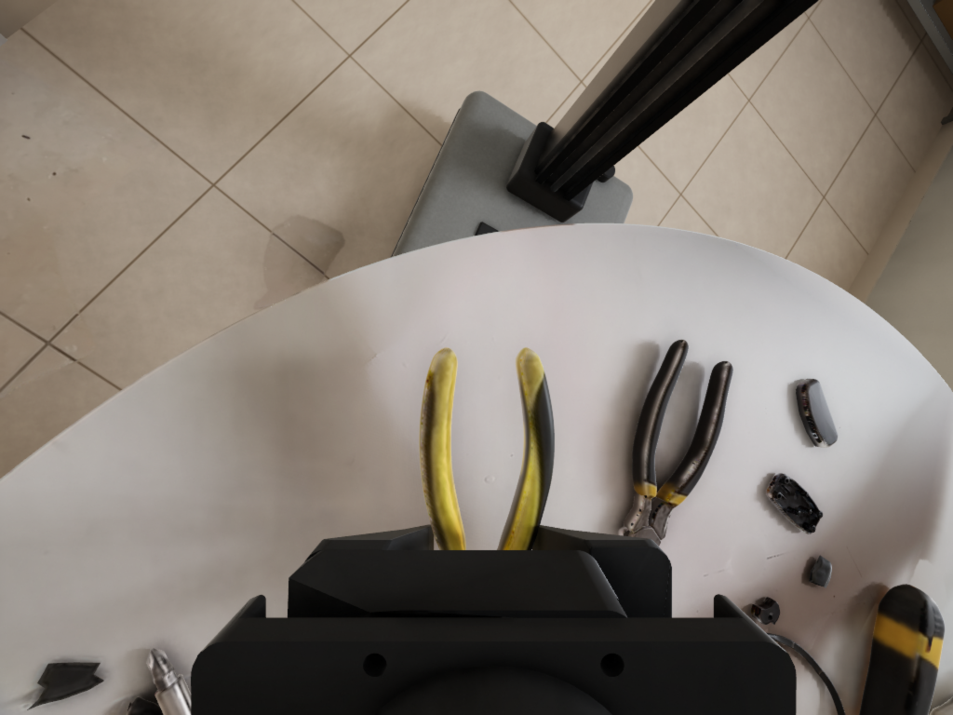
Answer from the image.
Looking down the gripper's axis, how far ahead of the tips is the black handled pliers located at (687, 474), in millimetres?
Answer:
About 58 millimetres.
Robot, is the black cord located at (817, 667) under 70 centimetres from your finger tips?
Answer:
yes
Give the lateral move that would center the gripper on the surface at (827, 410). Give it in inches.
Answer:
I'd say 9.5 inches to the right.
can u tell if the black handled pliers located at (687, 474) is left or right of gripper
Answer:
right
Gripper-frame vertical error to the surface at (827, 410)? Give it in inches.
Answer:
The gripper's vertical error to the surface at (827, 410), expressed in its own frame, is 1.7 inches up.
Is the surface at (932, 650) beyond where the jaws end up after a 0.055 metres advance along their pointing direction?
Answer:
yes
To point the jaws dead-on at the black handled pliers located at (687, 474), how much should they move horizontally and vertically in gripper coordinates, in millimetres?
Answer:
Move the gripper 122 millimetres to the right and 10 millimetres up.
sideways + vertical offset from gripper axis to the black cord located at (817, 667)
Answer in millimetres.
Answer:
In the gripper's frame, pointing the fingers straight at the black cord located at (817, 667) calls for a shift of 235 millimetres to the right and 136 millimetres down.
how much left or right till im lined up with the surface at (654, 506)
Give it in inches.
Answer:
Probably 4.0 inches to the right.
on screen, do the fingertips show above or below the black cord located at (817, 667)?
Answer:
The fingertips appear above the black cord located at (817, 667) in the picture.
